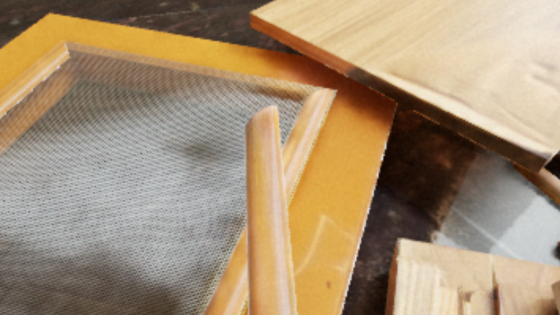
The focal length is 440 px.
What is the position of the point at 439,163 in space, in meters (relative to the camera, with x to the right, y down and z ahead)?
(0.130, 0.008, 0.363)

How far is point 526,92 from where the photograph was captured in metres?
0.334

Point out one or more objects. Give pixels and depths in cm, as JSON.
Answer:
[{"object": "wooden slab", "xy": [497, 27], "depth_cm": 40.3}]

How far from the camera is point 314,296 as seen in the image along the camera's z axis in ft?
0.774

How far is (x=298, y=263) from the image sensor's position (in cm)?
25.2

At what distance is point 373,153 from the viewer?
1.057 ft

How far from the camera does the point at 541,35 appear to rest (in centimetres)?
39.3

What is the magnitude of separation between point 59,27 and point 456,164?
40.3cm

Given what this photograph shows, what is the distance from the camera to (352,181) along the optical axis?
0.989 ft

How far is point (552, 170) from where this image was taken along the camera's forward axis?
0.356m

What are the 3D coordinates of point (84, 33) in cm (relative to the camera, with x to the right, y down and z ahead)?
(-19.3, -11.7, 45.2)

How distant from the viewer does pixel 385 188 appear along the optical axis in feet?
1.124
